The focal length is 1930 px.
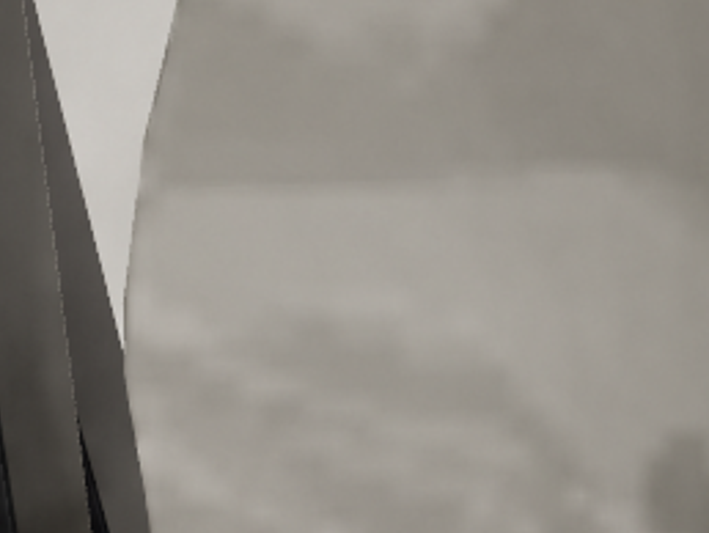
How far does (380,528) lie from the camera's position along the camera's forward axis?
0.078 meters

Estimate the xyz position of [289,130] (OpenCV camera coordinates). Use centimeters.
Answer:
(-0.2, -0.5, 6.9)

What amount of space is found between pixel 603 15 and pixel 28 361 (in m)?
0.120

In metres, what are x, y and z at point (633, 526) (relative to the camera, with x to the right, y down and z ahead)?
(0.011, 0.010, 0.076)

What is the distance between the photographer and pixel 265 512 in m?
0.079

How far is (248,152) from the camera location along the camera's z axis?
0.069 metres

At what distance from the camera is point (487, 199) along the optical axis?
0.229 ft

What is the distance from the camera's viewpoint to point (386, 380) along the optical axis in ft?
0.240

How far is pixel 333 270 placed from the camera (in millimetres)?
71

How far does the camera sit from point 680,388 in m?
0.073

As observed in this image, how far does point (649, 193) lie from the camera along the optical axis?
69mm

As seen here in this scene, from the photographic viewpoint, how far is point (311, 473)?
7.6 cm

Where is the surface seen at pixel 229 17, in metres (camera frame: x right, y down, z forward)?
(-0.004, -0.009, 0.067)
